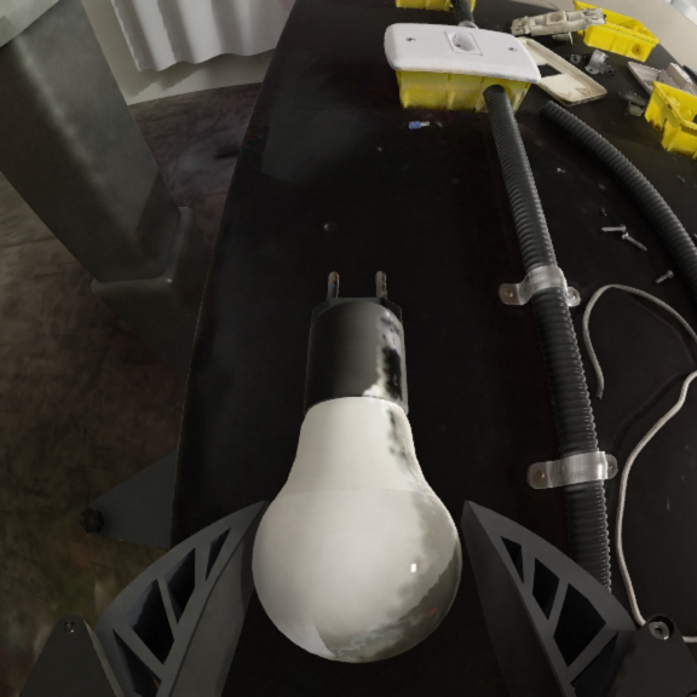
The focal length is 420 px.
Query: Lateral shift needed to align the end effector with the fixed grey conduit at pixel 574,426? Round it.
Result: 10 cm to the right
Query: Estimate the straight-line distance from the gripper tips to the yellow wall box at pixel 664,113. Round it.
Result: 43 cm
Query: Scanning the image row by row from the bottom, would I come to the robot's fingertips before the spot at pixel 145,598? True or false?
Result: false
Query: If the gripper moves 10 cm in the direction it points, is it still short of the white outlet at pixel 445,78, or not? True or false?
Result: true
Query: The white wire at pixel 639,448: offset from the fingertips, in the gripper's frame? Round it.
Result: 14 cm to the right, 2 cm down, 6 cm forward
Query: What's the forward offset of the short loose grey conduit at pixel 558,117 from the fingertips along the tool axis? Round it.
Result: 23 cm
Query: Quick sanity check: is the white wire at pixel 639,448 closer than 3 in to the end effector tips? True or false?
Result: false
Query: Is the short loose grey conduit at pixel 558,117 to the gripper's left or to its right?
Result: right
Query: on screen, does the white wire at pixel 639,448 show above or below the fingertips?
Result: above
